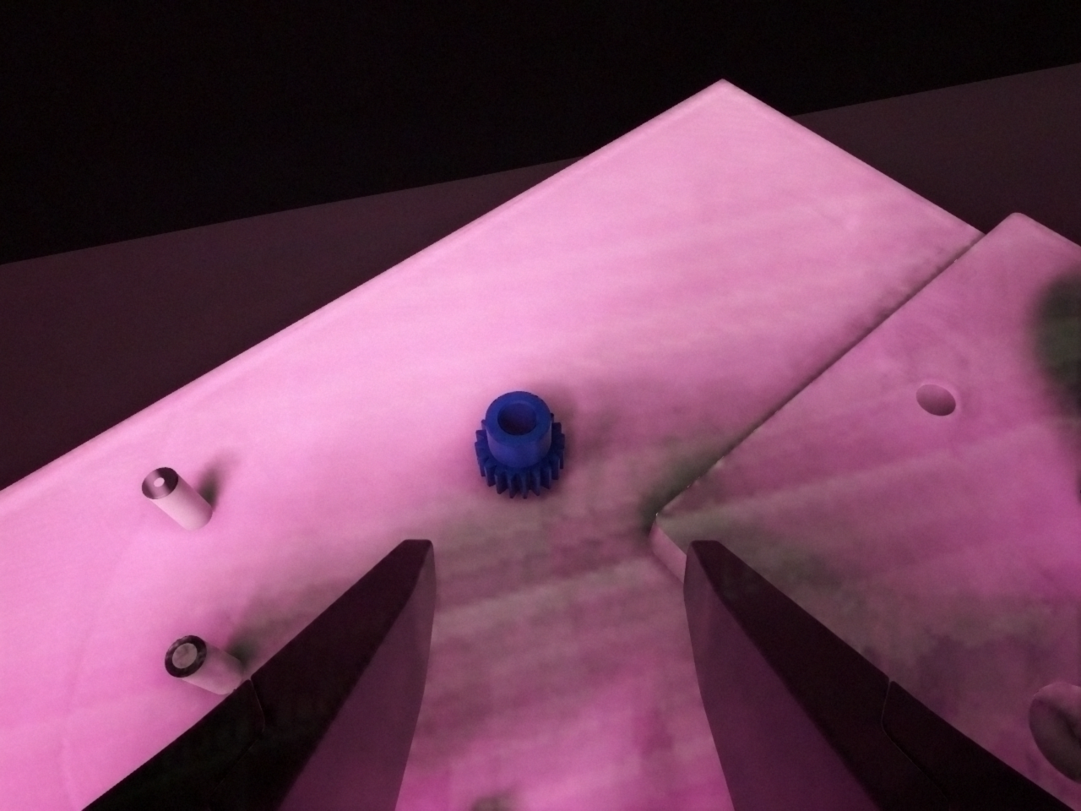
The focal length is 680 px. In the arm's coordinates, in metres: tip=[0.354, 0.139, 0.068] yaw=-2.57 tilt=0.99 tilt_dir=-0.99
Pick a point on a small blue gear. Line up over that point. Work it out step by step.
Small blue gear: pixel (517, 455)
Going straight down, the gripper lands at: (556, 650)
Error right in the image ~ -0.008 m
Error up in the image ~ 0.039 m
Image right, in the arm's axes = (cos(yaw), sin(yaw)) = (cos(-2.57), sin(-2.57)) = (-0.841, -0.541)
Image up, in the arm's axes = (-sin(yaw), cos(yaw)) = (0.541, -0.841)
Move = error right * image right + error up * image up = -0.008 * (-0.841, -0.541) + 0.039 * (0.541, -0.841) = (0.028, -0.028) m
Goal = tip + move = (0.354, 0.139) + (0.028, -0.028) = (0.382, 0.111) m
Length of the move = sqrt(0.028**2 + (-0.028)**2) = 0.040 m
Lined up before moving (within 0.02 m)? 0.040 >= 0.02, so no
